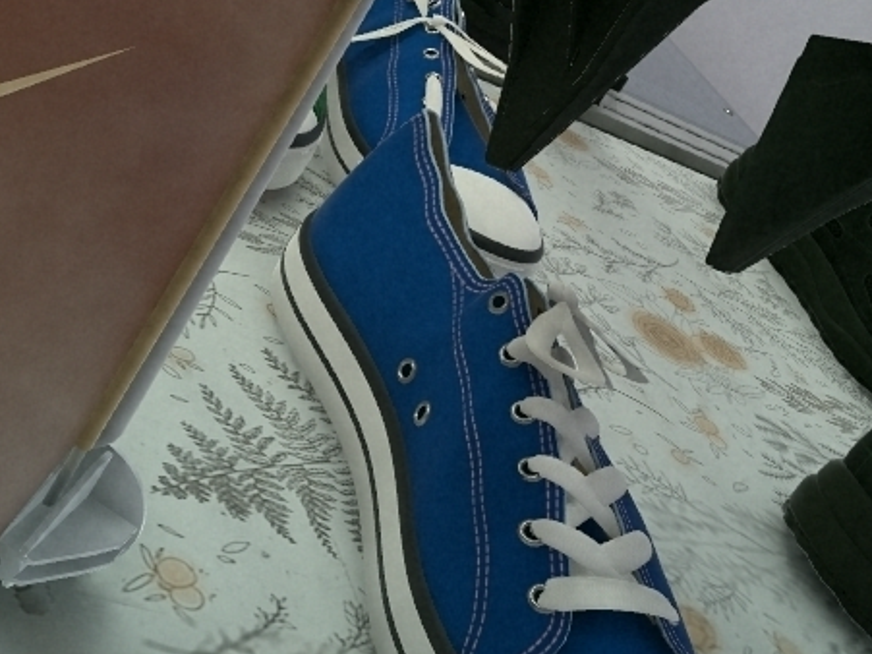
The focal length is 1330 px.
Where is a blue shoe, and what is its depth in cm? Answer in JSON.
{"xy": [474, 463], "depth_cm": 35.1}
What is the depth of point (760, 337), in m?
0.698
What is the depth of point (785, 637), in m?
0.461
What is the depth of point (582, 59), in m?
0.325
